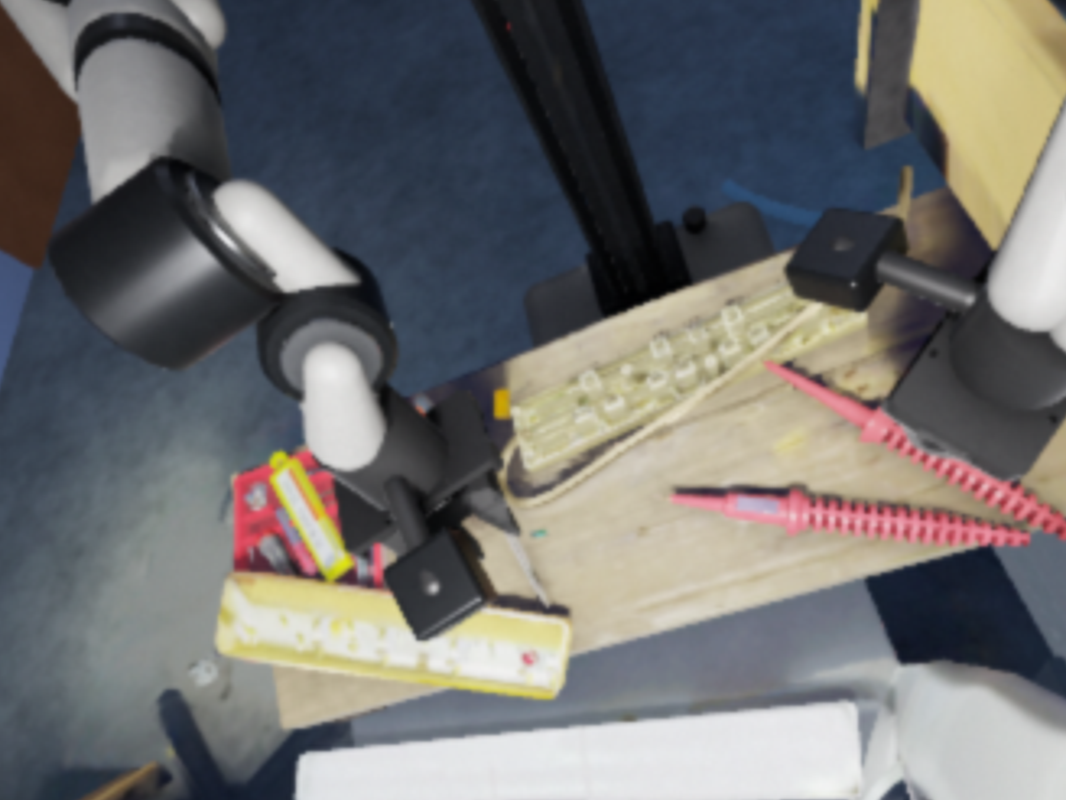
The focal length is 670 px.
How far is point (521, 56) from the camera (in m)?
0.695
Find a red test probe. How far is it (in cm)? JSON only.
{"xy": [888, 430], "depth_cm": 43.9}
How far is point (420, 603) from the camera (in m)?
0.322
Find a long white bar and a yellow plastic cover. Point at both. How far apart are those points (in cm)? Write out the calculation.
Long white bar: pixel (469, 769), depth ~ 50.4 cm
Yellow plastic cover: pixel (342, 616), depth ~ 52.6 cm
Gap in the image plane ~ 15.3 cm
Depth gap = 52.6 - 50.4 = 2.2 cm
Total distance = sqrt(gap in the image plane**2 + depth gap**2) = sqrt(15.3**2 + 2.2**2) = 15.5 cm
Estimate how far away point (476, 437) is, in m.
0.375
